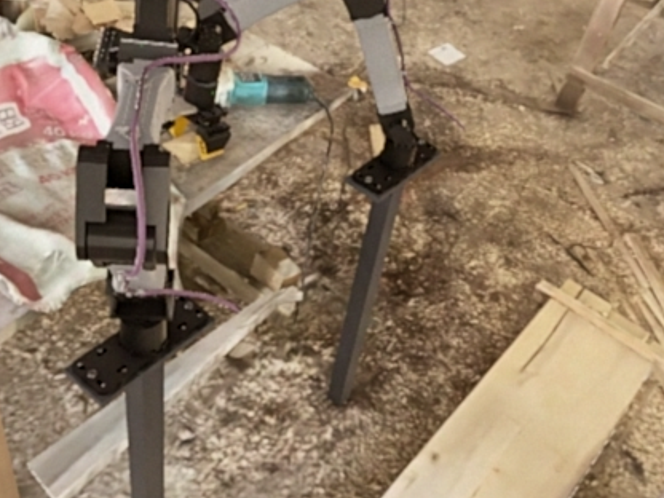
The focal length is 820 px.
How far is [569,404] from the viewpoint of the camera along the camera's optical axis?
2163 millimetres

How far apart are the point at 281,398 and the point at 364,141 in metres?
1.170

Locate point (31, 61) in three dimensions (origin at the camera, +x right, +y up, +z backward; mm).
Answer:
(-551, 345, -1526)

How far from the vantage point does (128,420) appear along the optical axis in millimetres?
1326

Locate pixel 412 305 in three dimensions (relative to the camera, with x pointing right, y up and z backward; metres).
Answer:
(0.237, -0.164, -2.383)

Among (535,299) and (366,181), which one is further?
(535,299)

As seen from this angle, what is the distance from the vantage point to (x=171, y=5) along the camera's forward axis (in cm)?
105.5

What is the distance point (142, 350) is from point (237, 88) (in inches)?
25.72

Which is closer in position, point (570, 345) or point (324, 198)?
point (570, 345)

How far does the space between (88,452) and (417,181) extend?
1.501 m

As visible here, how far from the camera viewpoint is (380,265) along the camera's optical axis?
5.775 ft

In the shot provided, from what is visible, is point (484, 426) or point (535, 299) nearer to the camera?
point (484, 426)

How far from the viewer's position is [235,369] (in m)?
2.112

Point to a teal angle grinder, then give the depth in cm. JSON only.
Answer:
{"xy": [248, 88], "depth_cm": 162.9}

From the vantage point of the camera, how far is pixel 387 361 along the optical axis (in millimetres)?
2225

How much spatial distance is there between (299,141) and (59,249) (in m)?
1.651

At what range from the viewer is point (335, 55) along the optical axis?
11.030ft

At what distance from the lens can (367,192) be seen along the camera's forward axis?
1506 millimetres
